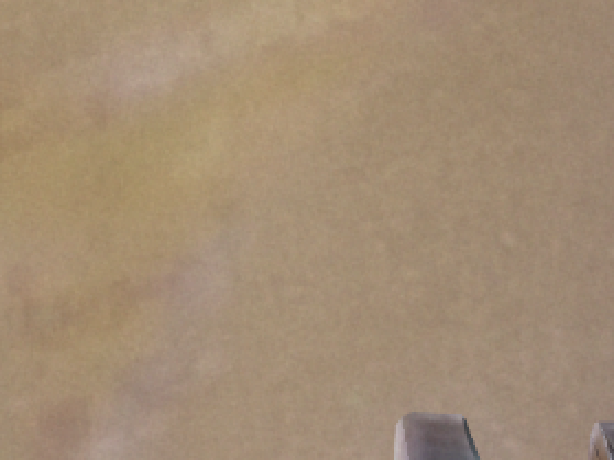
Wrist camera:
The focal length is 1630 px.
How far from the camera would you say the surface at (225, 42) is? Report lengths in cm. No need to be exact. about 31 cm
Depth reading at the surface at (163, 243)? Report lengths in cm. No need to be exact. about 29 cm
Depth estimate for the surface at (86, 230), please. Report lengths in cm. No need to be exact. about 29 cm
